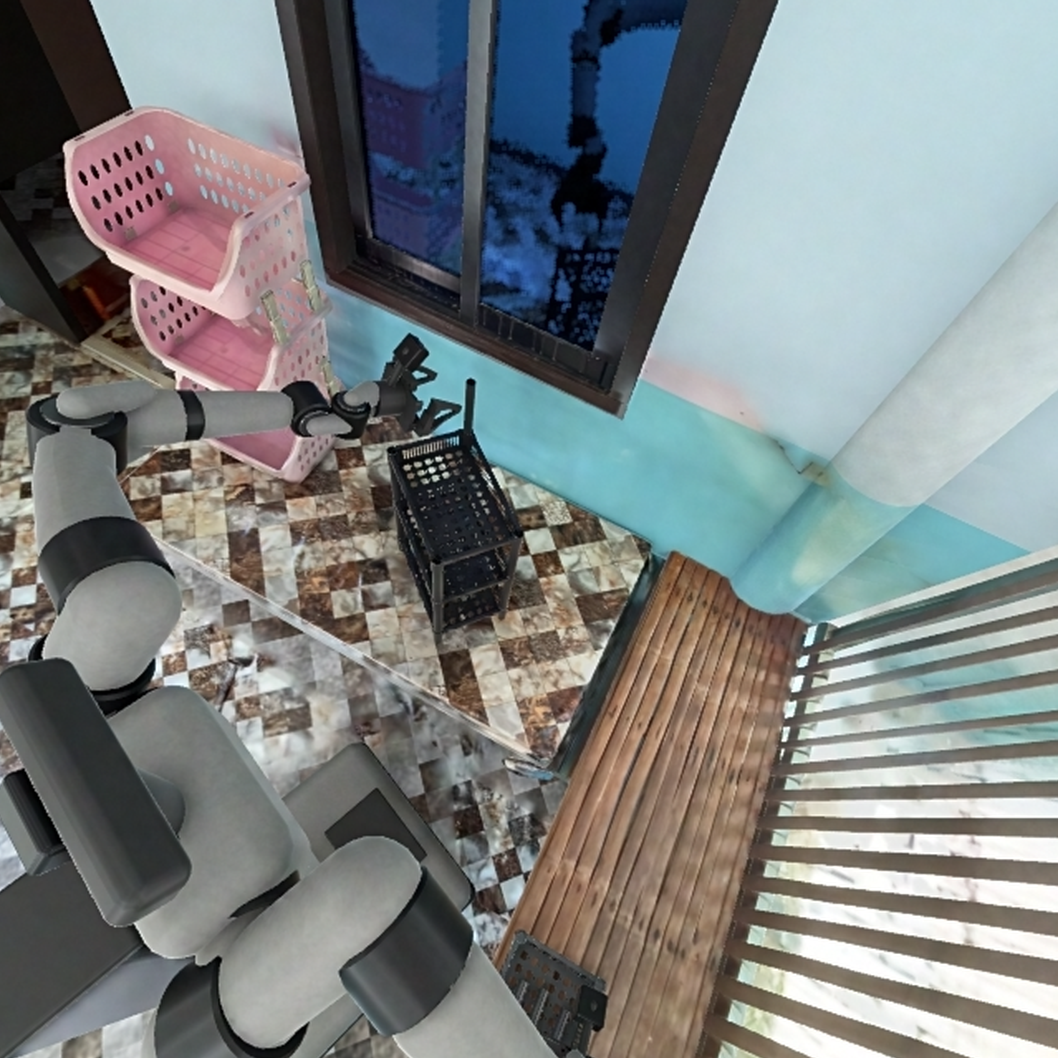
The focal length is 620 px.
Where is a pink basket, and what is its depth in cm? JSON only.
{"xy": [212, 235], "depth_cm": 116.8}
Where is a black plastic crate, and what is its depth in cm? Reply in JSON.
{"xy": [593, 981], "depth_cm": 102.2}
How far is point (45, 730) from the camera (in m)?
0.373
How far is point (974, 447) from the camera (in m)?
0.932
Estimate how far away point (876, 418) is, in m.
0.990
